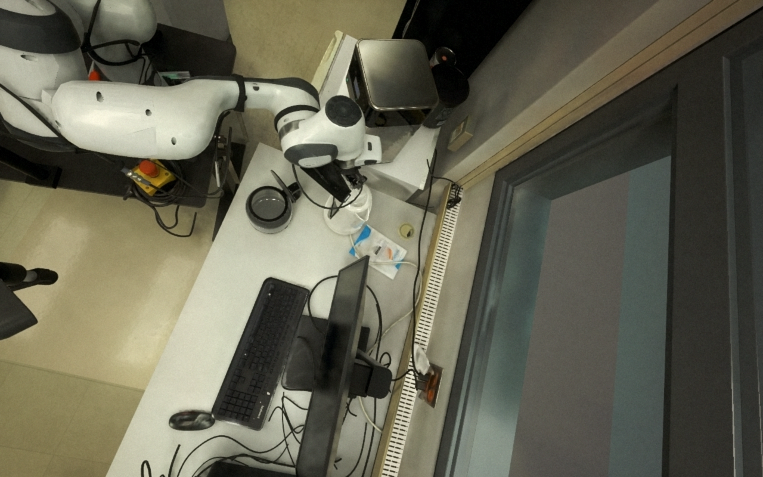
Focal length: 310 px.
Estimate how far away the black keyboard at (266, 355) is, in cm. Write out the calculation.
Actual size ~ 16.3 cm
Edges: (237, 345), (285, 362)
Apparent size = sqrt((285 - 237)**2 + (362 - 345)**2) = 51 px
Depth = focal length * actual size / apparent size = 310 * 16.3 / 51 = 99.1 cm
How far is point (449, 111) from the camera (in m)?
1.13
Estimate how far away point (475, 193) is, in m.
1.14
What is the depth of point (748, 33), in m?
0.46
